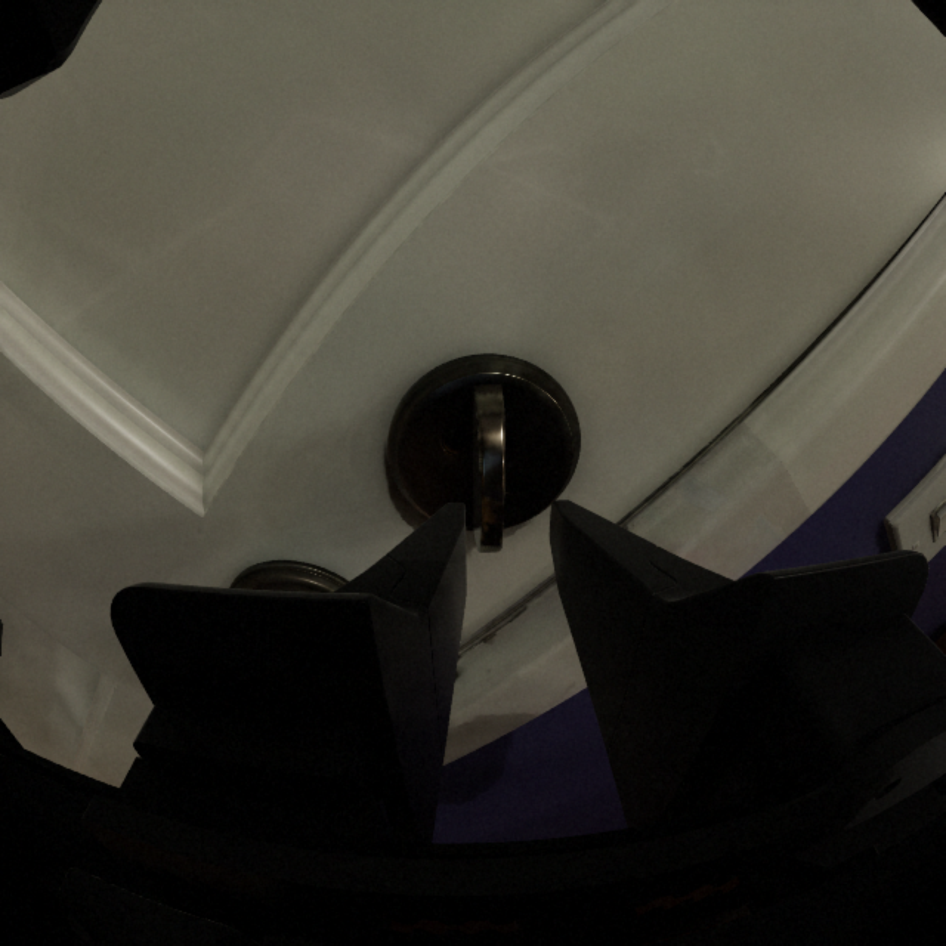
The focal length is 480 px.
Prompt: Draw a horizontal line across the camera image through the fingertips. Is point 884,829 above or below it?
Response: below

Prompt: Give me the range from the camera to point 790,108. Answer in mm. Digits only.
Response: 98

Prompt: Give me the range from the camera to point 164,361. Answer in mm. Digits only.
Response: 148

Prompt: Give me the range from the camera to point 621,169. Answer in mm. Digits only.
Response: 113

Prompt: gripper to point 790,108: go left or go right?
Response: right

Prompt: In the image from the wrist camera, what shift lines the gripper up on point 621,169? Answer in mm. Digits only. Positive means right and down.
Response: (+35, -91)

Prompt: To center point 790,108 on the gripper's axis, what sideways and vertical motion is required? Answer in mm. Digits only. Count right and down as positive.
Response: (+95, -125)

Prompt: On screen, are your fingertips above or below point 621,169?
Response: below

